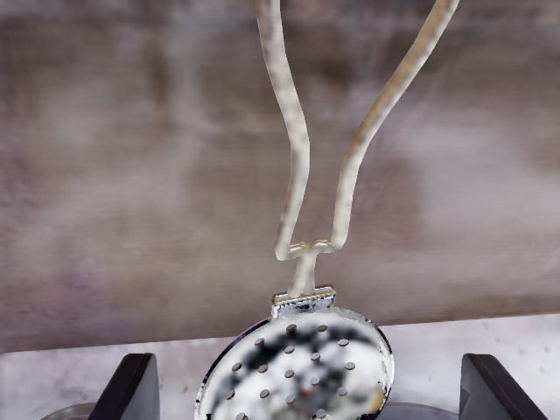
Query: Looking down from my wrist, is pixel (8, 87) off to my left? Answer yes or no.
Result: yes
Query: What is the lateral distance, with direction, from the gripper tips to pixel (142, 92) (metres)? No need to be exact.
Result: 0.04 m to the left
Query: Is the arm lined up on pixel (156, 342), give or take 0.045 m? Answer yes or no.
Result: no
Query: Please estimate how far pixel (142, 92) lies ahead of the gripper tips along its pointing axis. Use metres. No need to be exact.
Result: 0.02 m
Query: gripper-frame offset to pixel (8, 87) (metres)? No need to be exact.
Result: 0.07 m to the left, 0.07 m up, 0.01 m forward
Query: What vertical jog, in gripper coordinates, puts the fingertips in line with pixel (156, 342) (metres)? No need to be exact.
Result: 0.03 m down
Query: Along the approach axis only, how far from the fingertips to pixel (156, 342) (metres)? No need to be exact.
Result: 0.07 m
